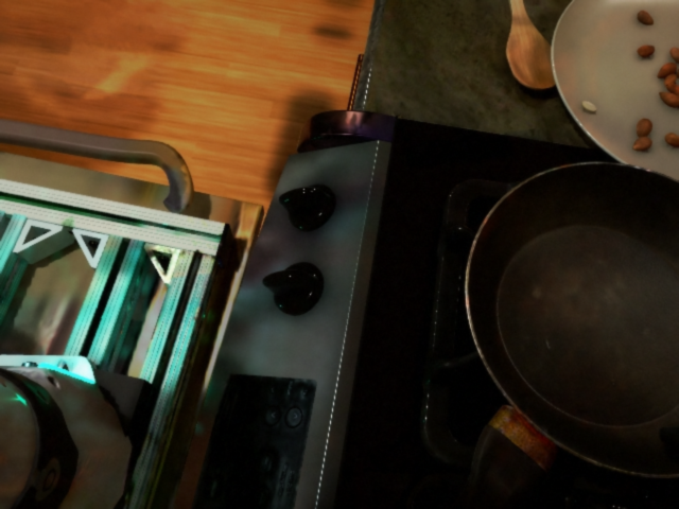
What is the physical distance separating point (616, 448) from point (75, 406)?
1.240 ft

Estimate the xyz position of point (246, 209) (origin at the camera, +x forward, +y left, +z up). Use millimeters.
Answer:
(643, 105, 51)

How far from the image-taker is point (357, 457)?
40.6 centimetres

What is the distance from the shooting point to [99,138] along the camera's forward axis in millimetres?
619

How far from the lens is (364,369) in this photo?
0.430 metres

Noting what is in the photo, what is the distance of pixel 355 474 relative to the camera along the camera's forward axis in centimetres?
40.2

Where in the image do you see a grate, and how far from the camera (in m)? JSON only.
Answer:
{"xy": [436, 441], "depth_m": 0.387}

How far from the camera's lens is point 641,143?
49.6cm

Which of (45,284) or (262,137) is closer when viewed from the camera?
(45,284)

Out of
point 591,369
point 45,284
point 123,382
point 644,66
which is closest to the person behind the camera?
point 591,369

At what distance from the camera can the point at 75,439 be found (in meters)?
0.409

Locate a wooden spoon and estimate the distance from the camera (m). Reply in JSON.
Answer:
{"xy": [527, 56], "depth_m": 0.545}

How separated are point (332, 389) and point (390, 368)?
0.047 metres

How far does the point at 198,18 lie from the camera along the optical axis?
5.694 ft

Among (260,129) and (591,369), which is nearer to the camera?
(591,369)

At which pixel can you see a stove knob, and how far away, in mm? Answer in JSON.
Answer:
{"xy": [307, 280], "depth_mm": 451}

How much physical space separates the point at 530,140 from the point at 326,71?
1.258m

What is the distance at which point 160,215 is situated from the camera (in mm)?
594

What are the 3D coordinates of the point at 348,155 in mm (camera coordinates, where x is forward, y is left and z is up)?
(515, -8, 90)

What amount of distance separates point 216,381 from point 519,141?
0.338 meters
